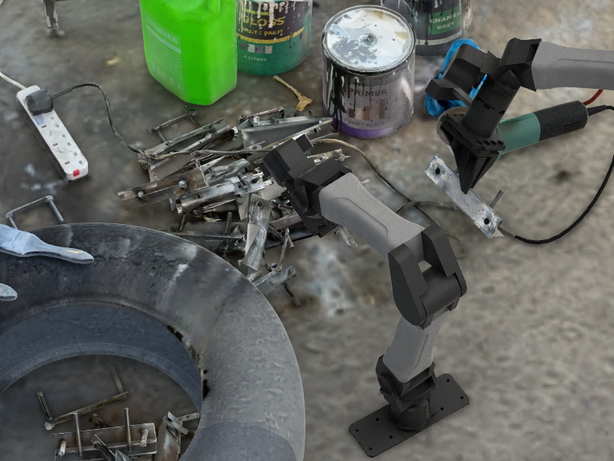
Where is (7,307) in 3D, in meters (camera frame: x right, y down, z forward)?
(-0.471, 0.121, 2.946)

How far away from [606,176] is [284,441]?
907 mm

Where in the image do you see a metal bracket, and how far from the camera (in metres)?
[145, 192], 3.280 metres

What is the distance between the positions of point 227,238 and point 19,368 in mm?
417

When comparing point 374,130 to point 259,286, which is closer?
point 259,286

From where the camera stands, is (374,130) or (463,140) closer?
(463,140)

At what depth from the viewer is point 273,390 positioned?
110.85 inches

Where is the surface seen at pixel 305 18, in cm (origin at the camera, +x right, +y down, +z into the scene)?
(-0.2, -39.3, 347.1)

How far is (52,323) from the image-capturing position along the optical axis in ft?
10.382

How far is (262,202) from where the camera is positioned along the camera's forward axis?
3247 mm

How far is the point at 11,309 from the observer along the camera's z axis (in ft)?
9.675

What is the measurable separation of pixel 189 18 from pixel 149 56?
0.201 metres

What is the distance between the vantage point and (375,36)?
10.942ft

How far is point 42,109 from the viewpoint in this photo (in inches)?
134.80

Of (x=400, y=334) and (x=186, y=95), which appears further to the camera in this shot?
(x=186, y=95)

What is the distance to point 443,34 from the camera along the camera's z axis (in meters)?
3.512

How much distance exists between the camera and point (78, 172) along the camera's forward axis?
3.353 meters

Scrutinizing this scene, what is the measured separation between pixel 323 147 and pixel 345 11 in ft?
0.818

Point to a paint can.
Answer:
(352, 103)
